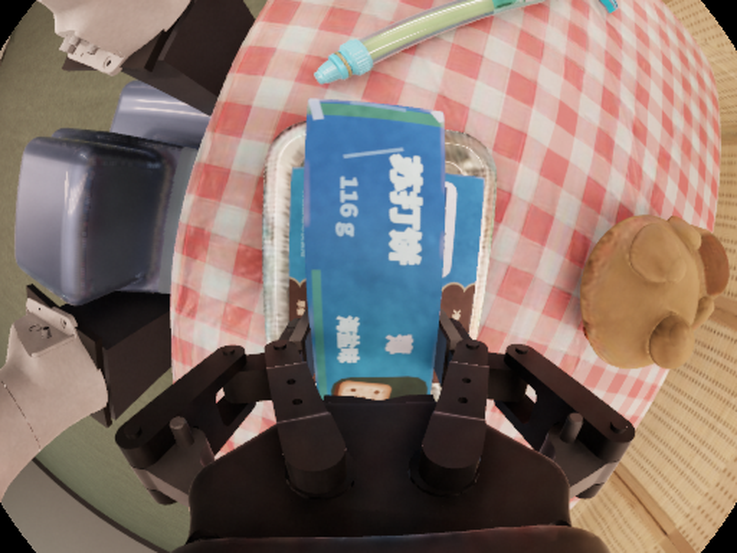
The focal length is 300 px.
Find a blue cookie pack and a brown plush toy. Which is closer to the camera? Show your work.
Blue cookie pack: pixel (357, 284), depth ≈ 11.7 cm
Brown plush toy: pixel (664, 294), depth ≈ 15.2 cm
Compare the depths: 11.7 < 15.2
Closer to the camera: blue cookie pack
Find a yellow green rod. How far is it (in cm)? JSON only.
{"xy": [433, 23], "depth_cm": 18.1}
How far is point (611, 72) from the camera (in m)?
0.207
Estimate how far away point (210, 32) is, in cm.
24.6
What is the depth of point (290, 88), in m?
0.220
